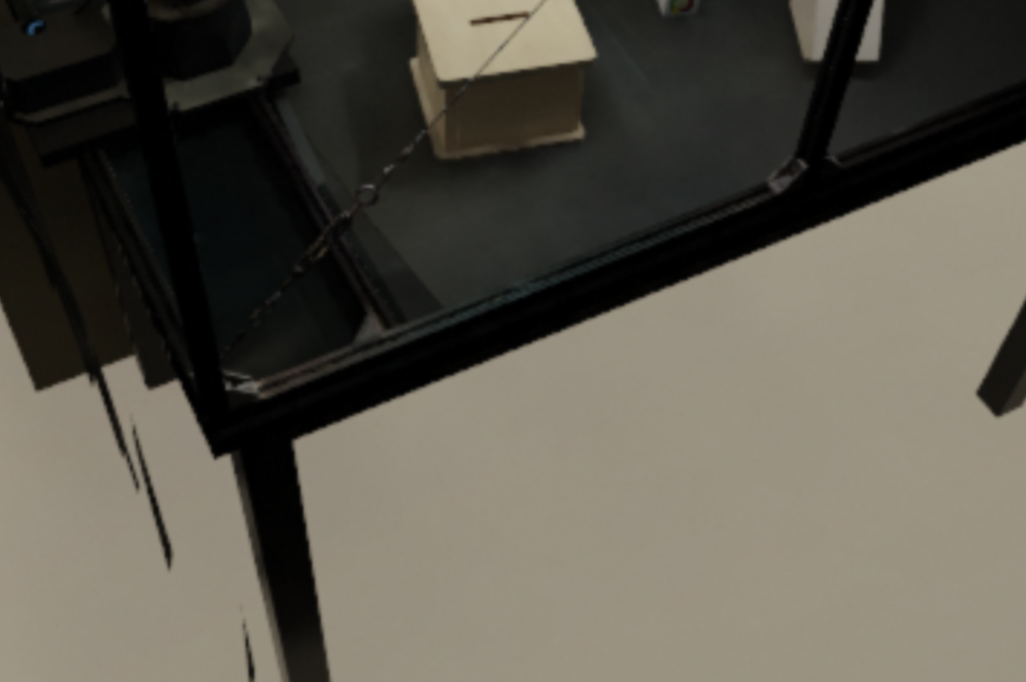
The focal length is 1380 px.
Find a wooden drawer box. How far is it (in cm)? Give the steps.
Pixel: (541, 99)
Edge pixels: (419, 50), (586, 28)
Apparent size = √((586 − 419)² + (50 − 28)²) = 168 px
Real size ≈ 16.8 cm
Distance = focal length × real size ÷ apparent size = 1380 × 16.8 ÷ 168 = 138.0 cm
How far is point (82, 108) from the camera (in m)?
1.353
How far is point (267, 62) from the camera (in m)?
1.395
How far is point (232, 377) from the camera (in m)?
1.151
